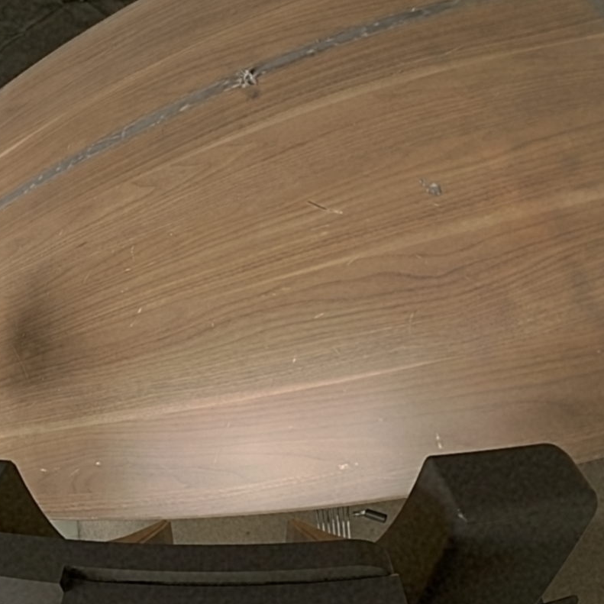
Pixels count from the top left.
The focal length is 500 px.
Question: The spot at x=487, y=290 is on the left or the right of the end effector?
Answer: right

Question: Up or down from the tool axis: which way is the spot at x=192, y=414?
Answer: down

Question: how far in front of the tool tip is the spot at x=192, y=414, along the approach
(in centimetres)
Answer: about 28.8 cm

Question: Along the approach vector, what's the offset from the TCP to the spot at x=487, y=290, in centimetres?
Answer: about 24.6 cm

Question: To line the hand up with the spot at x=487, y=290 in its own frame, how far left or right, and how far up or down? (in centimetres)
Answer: right by 21.9 cm and down by 1.7 cm

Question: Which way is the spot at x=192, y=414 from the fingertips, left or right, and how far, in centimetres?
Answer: left by 3.7 cm

